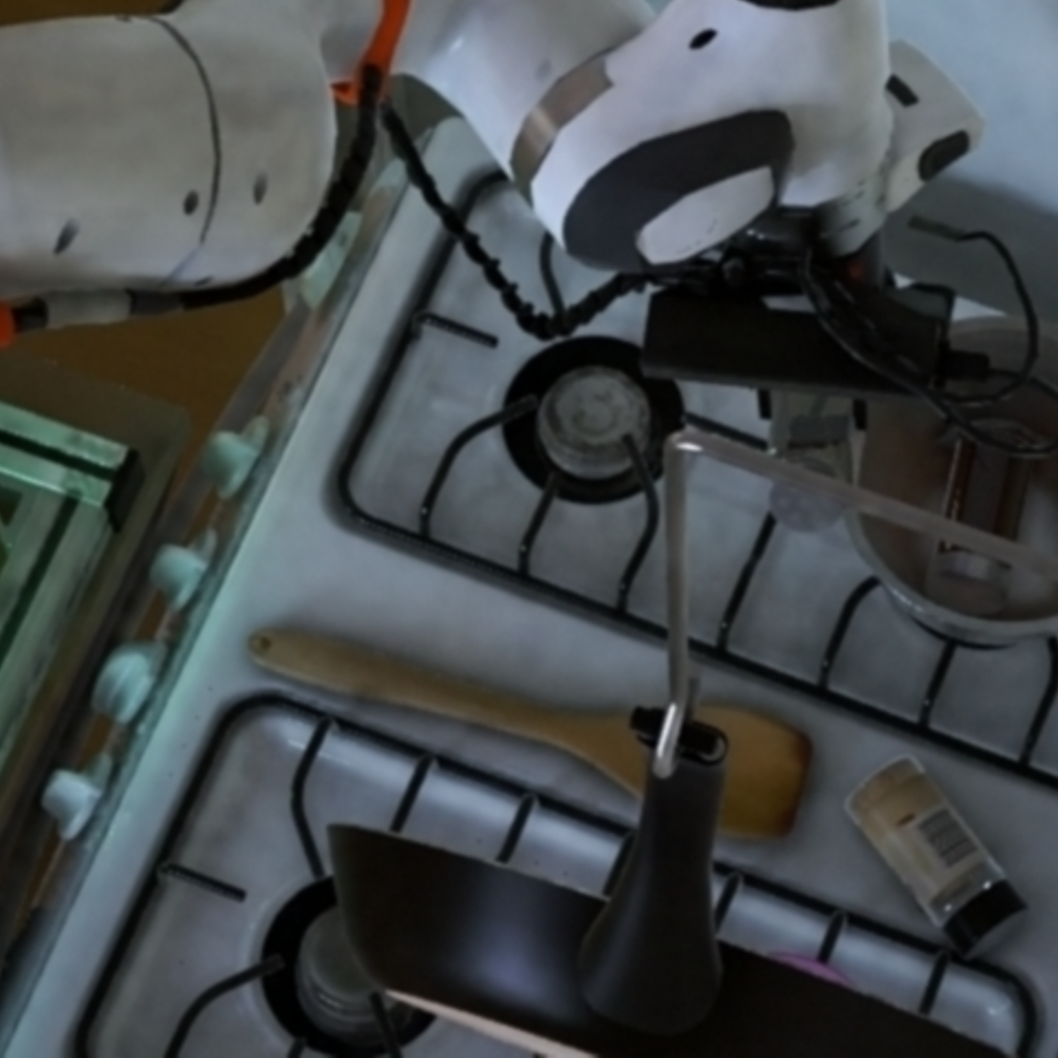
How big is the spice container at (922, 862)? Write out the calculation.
Physical span ≈ 8.3 cm
Edges: (870, 775), (969, 901)
Span in pixels = √((969 − 870)² + (901 − 775)²) = 160 px
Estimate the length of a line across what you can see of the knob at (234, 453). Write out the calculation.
Physical span ≈ 3.1 cm
Edges: (209, 440), (257, 465)
Span in pixels = √((257 − 209)² + (465 − 440)²) = 54 px
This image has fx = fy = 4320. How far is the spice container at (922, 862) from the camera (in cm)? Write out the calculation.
Distance = focal length × physical span ÷ span in pixels = 4320 × 8.3 ÷ 160 = 224.1 cm
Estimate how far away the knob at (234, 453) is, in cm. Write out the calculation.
Distance = focal length × physical span ÷ span in pixels = 4320 × 3.1 ÷ 54 = 248.0 cm
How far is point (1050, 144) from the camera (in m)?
2.38
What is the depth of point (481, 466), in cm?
238.3
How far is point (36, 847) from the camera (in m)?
2.43
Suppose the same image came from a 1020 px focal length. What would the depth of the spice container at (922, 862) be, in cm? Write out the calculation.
Distance = focal length × physical span ÷ span in pixels = 1020 × 8.3 ÷ 160 = 52.9 cm
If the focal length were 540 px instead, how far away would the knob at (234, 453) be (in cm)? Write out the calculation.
Distance = focal length × physical span ÷ span in pixels = 540 × 3.1 ÷ 54 = 31.0 cm
